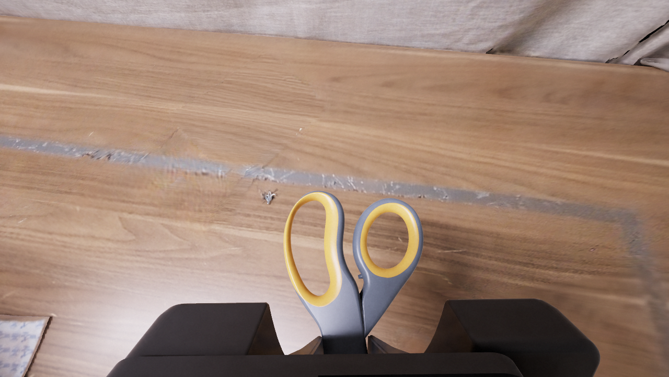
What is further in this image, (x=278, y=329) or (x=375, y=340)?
(x=278, y=329)

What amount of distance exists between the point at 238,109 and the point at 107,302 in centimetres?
27.7

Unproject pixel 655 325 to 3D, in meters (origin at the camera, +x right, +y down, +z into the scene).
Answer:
(0.305, 0.130, 0.245)

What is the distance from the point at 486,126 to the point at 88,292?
515mm

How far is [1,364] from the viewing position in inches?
9.87

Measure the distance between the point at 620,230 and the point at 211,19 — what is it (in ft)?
2.11

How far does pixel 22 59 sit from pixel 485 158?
763 mm

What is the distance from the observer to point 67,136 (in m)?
0.37

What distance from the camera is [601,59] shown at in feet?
1.29

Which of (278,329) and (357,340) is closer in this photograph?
(357,340)

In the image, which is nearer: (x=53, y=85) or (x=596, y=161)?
(x=596, y=161)

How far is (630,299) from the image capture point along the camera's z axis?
0.26 metres

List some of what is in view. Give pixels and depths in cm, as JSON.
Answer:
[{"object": "scissors", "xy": [339, 317], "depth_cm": 14.1}]

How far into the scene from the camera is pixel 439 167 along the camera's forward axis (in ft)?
1.07

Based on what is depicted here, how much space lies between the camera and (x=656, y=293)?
25.6 cm

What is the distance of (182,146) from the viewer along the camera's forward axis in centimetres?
35.4

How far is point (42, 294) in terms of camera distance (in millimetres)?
279

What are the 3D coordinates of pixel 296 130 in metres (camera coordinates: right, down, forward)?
(-0.053, -0.080, 0.358)
